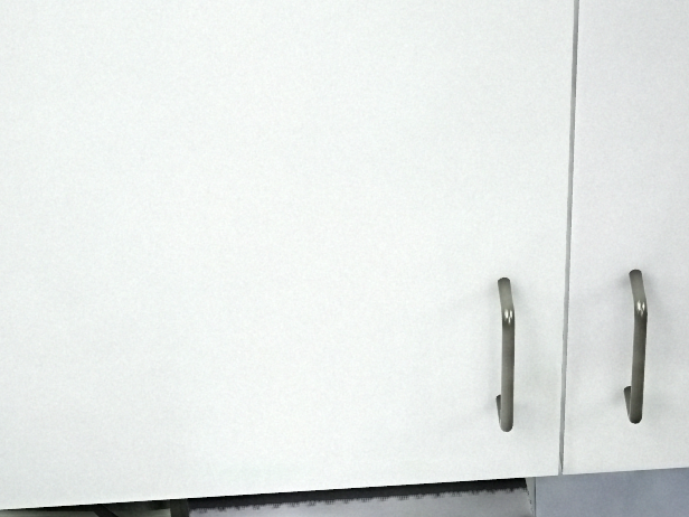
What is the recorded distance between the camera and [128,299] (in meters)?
2.34

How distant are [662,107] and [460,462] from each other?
1.034 ft

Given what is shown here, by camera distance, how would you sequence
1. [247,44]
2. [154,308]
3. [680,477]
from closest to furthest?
[247,44] < [154,308] < [680,477]

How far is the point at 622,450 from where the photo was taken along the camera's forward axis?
2.46 meters

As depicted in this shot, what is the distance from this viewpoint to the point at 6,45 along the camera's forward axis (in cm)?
219.4

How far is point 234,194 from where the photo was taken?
228.7 cm

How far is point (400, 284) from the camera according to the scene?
2348mm

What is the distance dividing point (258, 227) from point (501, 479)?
283 millimetres

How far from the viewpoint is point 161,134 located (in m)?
2.25

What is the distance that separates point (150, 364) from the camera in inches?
93.72

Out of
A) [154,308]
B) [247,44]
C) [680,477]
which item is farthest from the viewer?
[680,477]

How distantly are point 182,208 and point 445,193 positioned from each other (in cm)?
15.6

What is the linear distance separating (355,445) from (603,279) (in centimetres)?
20.4

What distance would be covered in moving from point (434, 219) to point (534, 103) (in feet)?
0.35

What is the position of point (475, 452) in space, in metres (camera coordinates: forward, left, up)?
(2.456, -0.083, -0.123)

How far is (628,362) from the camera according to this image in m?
2.41

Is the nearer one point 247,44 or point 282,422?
point 247,44

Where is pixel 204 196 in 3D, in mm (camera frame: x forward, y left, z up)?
(2286, 83, 37)

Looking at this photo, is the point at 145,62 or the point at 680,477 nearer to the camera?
the point at 145,62

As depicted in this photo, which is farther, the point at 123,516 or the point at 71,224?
the point at 123,516

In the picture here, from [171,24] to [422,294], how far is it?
0.27 meters

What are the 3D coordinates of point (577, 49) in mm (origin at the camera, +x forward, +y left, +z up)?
(2227, -134, 120)

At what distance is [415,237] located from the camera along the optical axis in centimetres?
232.2
